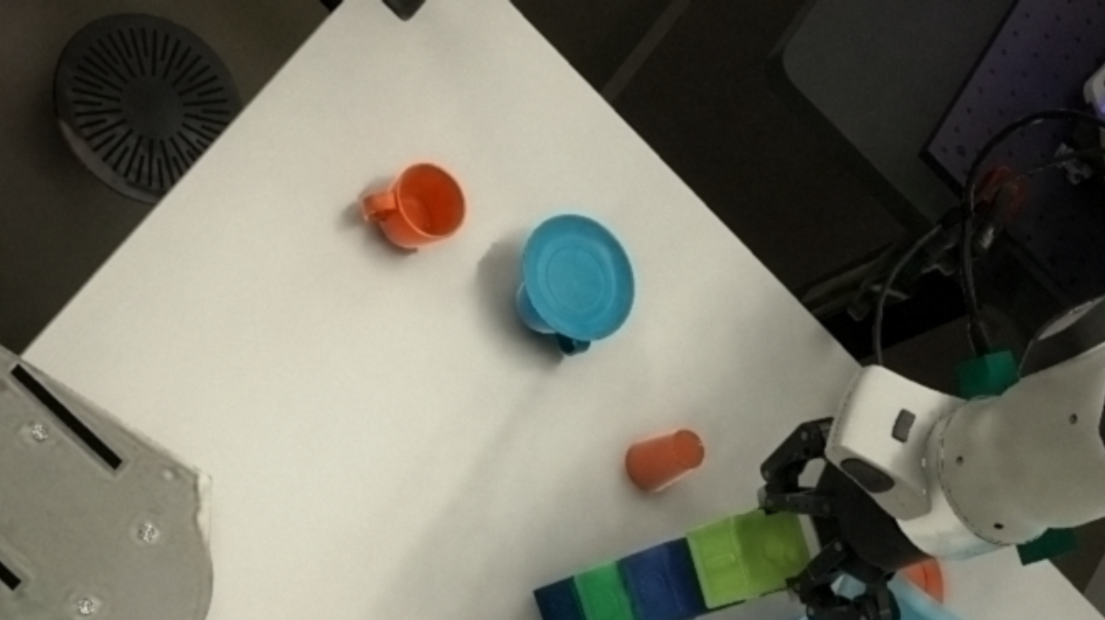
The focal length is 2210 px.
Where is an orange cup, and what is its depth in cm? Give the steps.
Pixel: (431, 198)
Endpoints: (384, 233), (458, 181)
Size in the image = √((458 - 384)² + (233 - 181)²) = 90 px
True size ≈ 6.6 cm
Distance from the camera = focal length × true size / size in the image = 2210 × 6.6 / 90 = 162.1 cm
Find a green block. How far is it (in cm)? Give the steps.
Pixel: (757, 563)
Endpoints: (696, 569), (804, 538)
Size in the image = √((804 - 696)² + (569 - 538)²) = 112 px
True size ≈ 7.4 cm
Distance from the camera = focal length × true size / size in the image = 2210 × 7.4 / 112 = 146.0 cm
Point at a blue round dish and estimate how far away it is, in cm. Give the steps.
Pixel: (576, 254)
Endpoints: (578, 214), (578, 339)
Size in the image = 339 - 214 = 125 px
True size ≈ 9.7 cm
Distance from the camera = focal length × true size / size in the image = 2210 × 9.7 / 125 = 171.5 cm
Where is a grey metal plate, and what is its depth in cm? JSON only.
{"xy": [83, 592], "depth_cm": 144.1}
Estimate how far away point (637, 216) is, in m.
1.758
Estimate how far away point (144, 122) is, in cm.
233.6
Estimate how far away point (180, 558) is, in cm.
147.9
